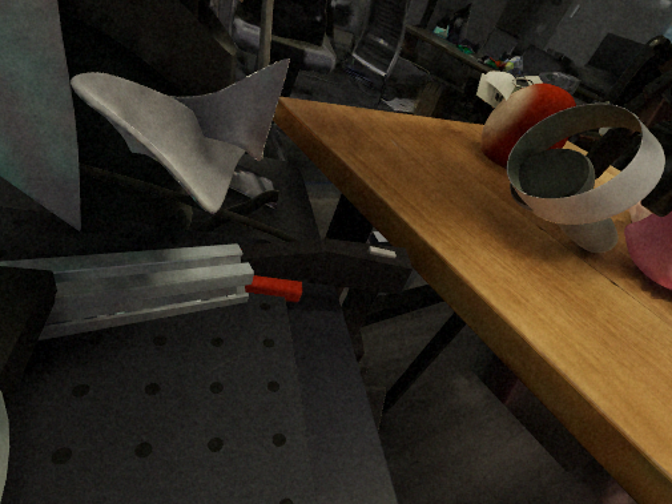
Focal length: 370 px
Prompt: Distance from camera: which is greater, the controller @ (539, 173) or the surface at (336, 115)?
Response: The surface at (336, 115)

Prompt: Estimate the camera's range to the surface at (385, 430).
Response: 110 centimeters

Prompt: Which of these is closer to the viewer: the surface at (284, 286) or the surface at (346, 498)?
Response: The surface at (346, 498)

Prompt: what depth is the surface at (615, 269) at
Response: 30 centimeters

